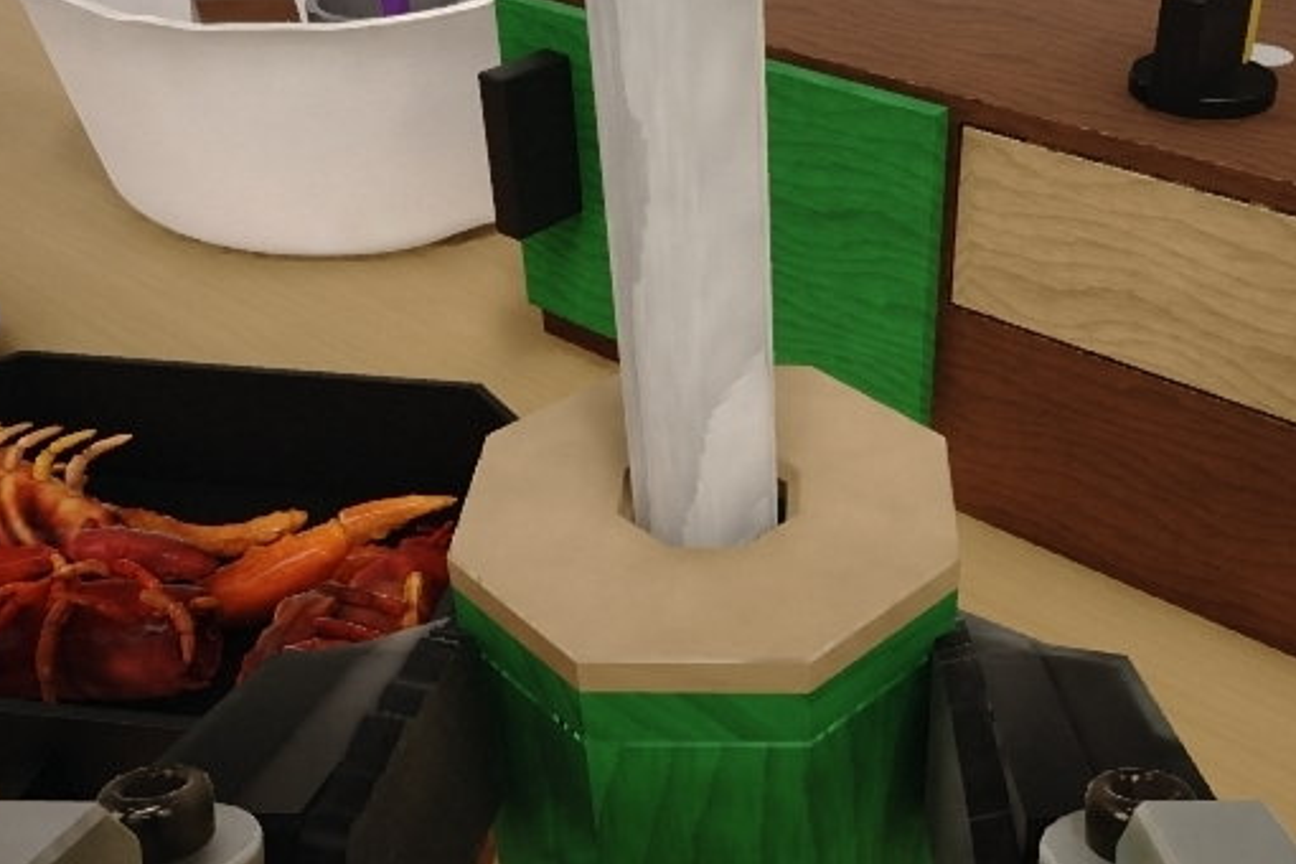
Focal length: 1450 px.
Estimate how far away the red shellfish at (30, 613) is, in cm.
31.5
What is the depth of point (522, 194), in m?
0.39
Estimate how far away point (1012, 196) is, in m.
0.33
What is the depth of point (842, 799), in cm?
10.9
